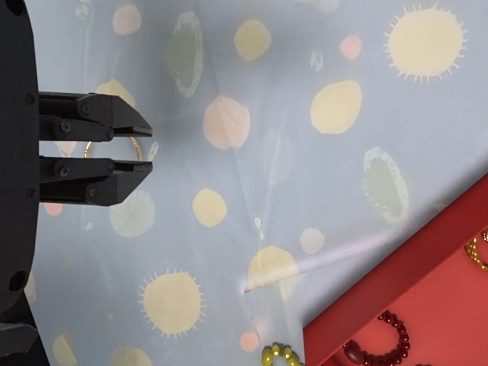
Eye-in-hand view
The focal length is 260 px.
Give me the in-plane correction for aiming the gripper at the red bead bracelet at pixel (354,351). Use m.
Answer:
0.16 metres right, then 0.18 metres down
Give me the in-plane correction for aiming the gripper at the spot at (321,339). Use m.
Answer:
0.13 metres right, then 0.16 metres down
Going 0.032 metres along the direction the fingers point: short of the red bead bracelet at pixel (354,351) still? True or false?
Answer:
true
How far must the end effector move forward until its tips are level with the spot at (321,339) in m?
Answer:
approx. 0.06 metres
